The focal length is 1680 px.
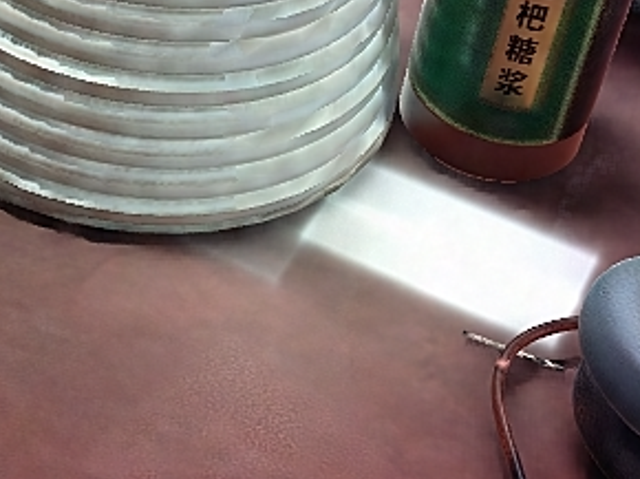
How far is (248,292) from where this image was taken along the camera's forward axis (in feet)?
1.578

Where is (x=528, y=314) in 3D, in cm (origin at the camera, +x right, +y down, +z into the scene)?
(6.1, 2.2, 49.2)

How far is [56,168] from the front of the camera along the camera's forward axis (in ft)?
1.557

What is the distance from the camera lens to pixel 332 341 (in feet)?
1.550

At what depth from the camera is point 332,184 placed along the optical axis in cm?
51.1

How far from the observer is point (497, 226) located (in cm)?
51.7

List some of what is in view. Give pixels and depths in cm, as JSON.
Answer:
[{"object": "brown bottle", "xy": [495, 102], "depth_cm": 50.6}, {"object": "white ribbed cone", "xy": [65, 9], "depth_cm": 44.8}]

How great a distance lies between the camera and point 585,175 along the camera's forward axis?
54.1 centimetres

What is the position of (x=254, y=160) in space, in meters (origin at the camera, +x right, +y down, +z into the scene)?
(-0.019, -0.023, 0.483)

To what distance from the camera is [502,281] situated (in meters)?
0.500

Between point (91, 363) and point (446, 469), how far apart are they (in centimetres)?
9.9

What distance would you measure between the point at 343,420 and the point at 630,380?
82mm

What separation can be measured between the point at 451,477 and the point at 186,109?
124 mm

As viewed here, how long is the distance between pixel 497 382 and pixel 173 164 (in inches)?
4.30

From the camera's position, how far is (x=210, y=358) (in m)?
0.461
